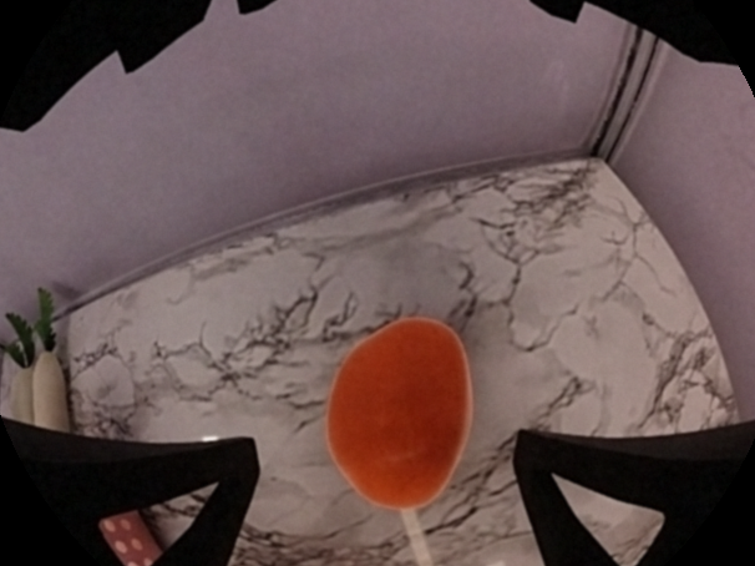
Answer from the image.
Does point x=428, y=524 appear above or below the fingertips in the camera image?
Point x=428, y=524 appears below the fingertips in the camera image.
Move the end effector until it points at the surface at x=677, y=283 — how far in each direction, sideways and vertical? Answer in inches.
That's 10.3 inches right and 1.9 inches up.
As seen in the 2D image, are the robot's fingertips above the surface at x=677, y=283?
No.
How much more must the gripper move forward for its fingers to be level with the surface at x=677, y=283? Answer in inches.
Something like 3.2 inches.
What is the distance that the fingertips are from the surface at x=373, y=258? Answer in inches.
About 5.4 inches straight-line.
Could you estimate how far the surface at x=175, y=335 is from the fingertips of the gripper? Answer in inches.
7.5 inches away.
